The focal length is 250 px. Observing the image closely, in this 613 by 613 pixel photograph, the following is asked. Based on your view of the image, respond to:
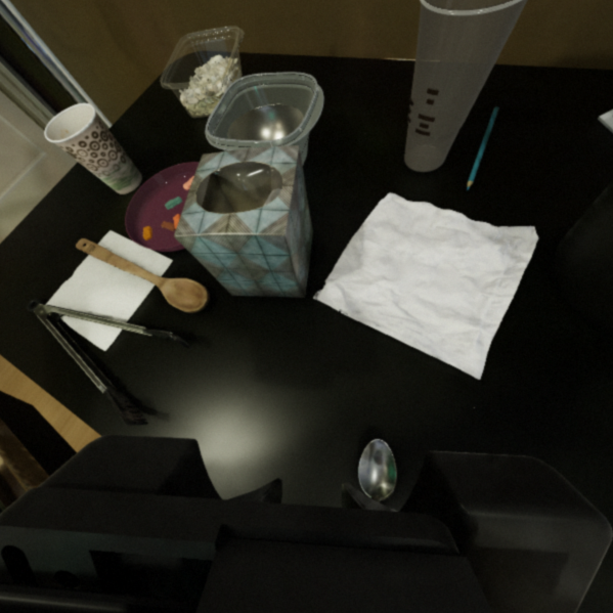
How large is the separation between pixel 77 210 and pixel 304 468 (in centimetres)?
62.3

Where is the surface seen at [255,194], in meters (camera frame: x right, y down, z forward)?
(-0.068, -0.139, 0.324)

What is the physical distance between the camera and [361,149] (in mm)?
432

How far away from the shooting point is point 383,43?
50.7 centimetres

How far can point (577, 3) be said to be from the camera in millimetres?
381

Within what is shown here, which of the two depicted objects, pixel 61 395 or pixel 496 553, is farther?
pixel 61 395

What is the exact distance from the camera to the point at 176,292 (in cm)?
36.1

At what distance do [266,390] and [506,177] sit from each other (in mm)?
437

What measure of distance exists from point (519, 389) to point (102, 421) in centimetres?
49.0

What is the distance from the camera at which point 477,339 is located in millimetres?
279

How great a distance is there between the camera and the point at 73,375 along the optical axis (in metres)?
0.343

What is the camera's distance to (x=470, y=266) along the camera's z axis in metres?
0.314

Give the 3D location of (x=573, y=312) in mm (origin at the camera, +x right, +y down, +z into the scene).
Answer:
(290, 10, 281)

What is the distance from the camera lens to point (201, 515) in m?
0.030

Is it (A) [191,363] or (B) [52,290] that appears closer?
(A) [191,363]

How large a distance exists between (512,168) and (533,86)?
184 millimetres

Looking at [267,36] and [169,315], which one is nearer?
[169,315]
